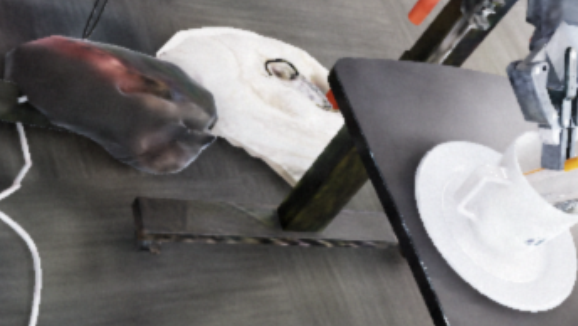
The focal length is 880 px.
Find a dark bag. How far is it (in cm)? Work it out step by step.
Location: (76, 89)
Edges: (5, 63), (216, 137)
Size in pixels = √((216 - 5)² + (137 - 63)²) = 224 px
Actual size ≈ 37.0 cm
Depth = focal length · actual size / size in pixels = 880 · 37.0 / 224 = 145.4 cm
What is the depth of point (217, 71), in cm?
167.8
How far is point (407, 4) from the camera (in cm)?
233.8
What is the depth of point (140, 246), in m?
1.440
